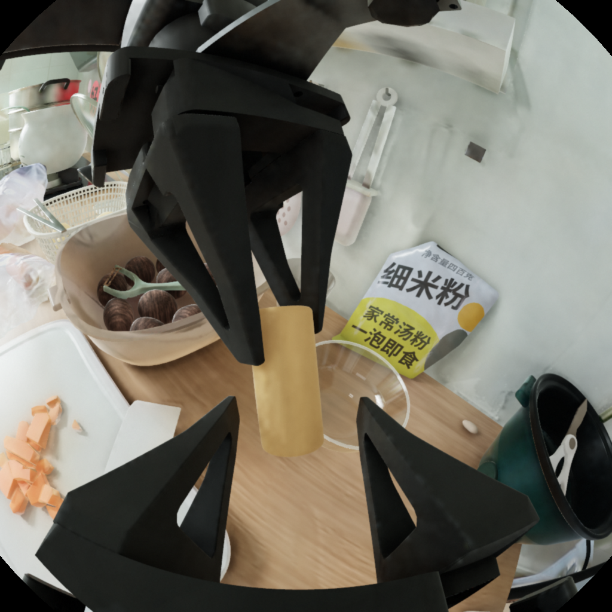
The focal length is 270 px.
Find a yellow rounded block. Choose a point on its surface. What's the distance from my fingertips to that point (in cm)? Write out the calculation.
Where the fingertips would meet: at (297, 409), depth ≈ 10.5 cm
Yellow rounded block: at (288, 381), depth ≈ 9.0 cm
Ahead = object depth - fingertip depth = 9.0 - 10.5 = -1.5 cm
Right of the fingertips ≈ -0.3 cm
Down from the fingertips ≈ -1.6 cm
Total distance = sqrt(ahead^2 + right^2 + down^2) = sqrt((-1.5)^2 + (-0.3)^2 + (-1.6)^2) = 2.2 cm
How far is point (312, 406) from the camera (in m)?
0.093
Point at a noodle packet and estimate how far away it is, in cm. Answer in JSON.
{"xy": [403, 326], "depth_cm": 32.6}
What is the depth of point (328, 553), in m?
0.164
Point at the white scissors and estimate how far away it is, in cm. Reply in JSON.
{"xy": [570, 448], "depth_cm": 17.9}
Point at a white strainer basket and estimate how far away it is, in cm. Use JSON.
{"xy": [33, 228], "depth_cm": 26.4}
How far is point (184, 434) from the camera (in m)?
0.066
